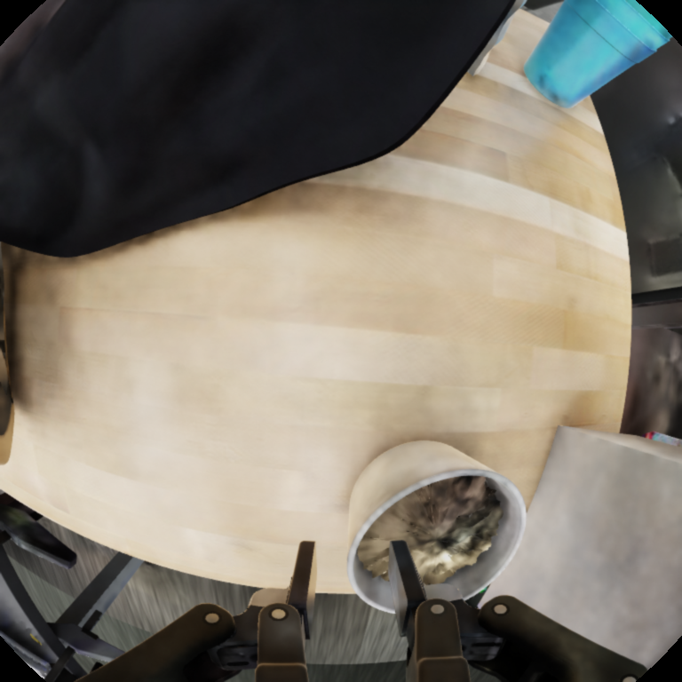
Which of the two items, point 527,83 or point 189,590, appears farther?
point 189,590

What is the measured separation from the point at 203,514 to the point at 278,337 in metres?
0.118

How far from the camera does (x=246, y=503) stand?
0.511 feet

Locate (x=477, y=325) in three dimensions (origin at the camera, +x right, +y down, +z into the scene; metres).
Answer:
(0.077, -0.009, 0.164)

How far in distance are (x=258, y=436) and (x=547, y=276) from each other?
20.0cm

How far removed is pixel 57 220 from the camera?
0.109 metres

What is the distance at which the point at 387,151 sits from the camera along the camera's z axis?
7.8cm

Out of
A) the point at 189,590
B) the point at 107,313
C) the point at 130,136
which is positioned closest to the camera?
the point at 130,136

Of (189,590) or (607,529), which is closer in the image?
(607,529)

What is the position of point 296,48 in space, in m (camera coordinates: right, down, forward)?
(-0.013, -0.085, 0.061)

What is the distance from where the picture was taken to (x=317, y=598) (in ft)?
3.857

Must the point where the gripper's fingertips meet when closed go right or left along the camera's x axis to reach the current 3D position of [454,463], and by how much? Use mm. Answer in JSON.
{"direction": "right", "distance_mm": 41}

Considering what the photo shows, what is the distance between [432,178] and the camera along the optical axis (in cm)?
16.2

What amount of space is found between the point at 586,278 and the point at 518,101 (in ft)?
0.492

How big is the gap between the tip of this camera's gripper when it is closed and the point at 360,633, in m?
1.902

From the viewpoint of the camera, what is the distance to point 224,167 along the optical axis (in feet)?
0.376

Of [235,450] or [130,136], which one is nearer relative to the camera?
[130,136]

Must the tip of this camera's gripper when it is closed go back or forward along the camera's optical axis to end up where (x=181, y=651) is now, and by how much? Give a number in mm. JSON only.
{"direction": "back", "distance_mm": 66}

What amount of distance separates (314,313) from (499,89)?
23.2 centimetres

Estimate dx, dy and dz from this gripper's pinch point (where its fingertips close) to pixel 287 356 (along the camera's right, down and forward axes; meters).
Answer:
(-0.033, -0.083, 0.050)

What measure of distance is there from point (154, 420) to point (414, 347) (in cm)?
15.2

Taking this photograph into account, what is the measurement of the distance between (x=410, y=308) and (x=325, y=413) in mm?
71

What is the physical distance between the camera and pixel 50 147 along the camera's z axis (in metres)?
0.079

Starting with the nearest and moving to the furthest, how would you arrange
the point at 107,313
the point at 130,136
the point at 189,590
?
the point at 130,136 < the point at 107,313 < the point at 189,590

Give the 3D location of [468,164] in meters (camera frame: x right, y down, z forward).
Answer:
(0.081, -0.111, 0.163)

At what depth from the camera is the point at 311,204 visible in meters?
0.157

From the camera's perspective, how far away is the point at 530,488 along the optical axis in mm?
168
